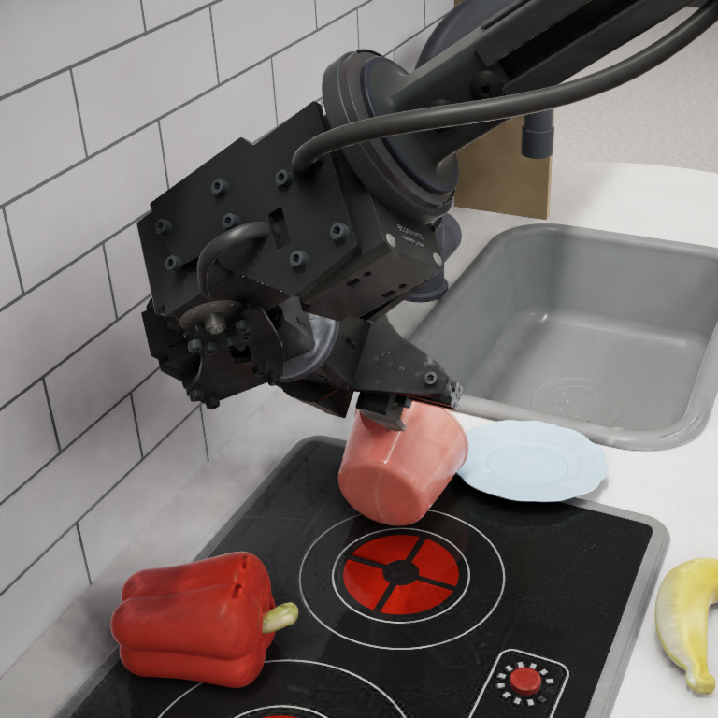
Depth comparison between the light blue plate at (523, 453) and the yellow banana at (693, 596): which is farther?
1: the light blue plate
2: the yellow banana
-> 1
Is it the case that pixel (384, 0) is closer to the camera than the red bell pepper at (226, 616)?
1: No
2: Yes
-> 1
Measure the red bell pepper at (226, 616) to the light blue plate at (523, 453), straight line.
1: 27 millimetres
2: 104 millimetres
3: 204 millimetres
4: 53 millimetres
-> 3
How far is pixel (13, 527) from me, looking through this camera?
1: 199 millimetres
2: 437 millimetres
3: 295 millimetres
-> 2
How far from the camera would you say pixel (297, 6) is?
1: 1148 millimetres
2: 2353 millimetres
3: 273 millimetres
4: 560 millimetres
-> 4
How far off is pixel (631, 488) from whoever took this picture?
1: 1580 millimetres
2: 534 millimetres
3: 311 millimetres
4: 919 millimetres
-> 2
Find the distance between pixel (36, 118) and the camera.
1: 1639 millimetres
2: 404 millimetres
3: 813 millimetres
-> 2
